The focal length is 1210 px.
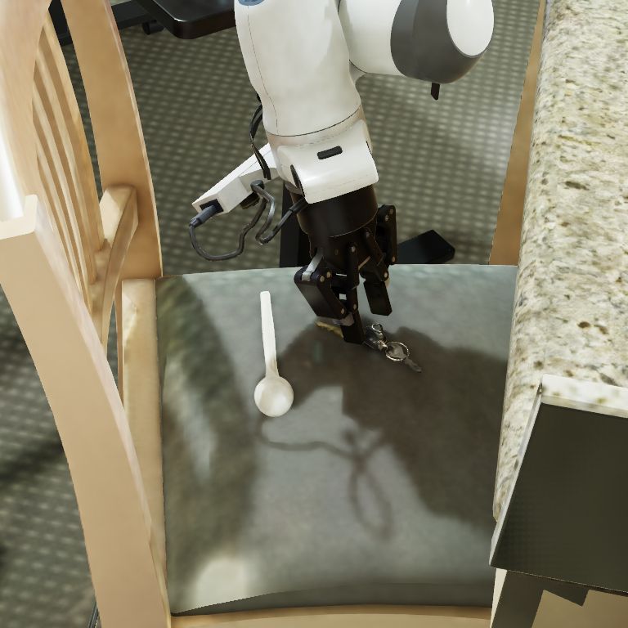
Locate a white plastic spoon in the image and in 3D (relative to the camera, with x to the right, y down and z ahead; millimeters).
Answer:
(275, 392), at (-36, 72, 1116)

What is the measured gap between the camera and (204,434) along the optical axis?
110.1 cm

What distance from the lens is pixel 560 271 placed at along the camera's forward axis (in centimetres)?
77.4

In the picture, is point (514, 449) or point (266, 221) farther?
point (266, 221)

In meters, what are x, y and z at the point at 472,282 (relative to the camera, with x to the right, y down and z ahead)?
(0.169, -0.034, 1.289)

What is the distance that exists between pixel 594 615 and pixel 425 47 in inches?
19.26

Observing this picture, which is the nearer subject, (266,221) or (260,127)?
(266,221)

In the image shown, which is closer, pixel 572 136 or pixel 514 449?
pixel 514 449

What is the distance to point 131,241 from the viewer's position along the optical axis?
4.092ft

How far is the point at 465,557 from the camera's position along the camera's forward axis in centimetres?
103.2

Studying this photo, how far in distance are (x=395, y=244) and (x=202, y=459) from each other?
28.1cm

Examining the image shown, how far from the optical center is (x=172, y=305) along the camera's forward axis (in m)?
1.24

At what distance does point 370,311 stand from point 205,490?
257mm

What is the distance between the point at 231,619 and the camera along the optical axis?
100.2 centimetres

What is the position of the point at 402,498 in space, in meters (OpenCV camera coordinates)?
(0.078, 0.161, 1.055)

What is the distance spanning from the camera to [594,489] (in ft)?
1.92

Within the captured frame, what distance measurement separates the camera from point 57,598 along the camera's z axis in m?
1.67

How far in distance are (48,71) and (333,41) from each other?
9.18 inches
